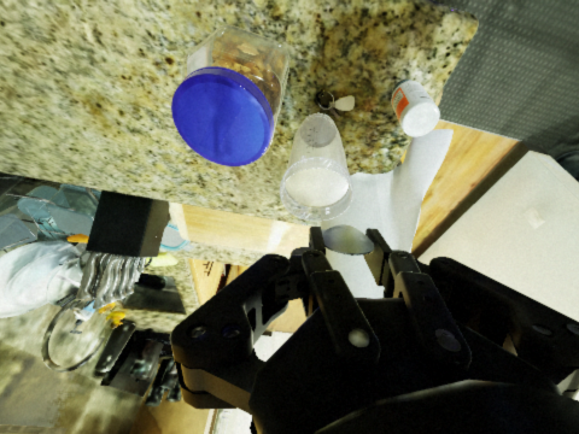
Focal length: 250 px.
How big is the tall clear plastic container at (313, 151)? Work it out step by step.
Physical size: about 16.4 cm
Edges: (299, 126), (325, 220)
Apparent size = sqrt((325 - 299)^2 + (220 - 126)^2) = 98 px
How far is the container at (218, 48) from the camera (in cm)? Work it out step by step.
Physical size: about 11.7 cm
Edges: (205, 38), (280, 106)
Apparent size = sqrt((280 - 205)^2 + (106 - 38)^2) = 101 px
Distance from the camera = focal length * physical size / apparent size = 250 * 11.7 / 101 = 29.0 cm
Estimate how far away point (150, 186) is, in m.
0.59
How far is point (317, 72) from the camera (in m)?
0.40
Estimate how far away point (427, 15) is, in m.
0.34
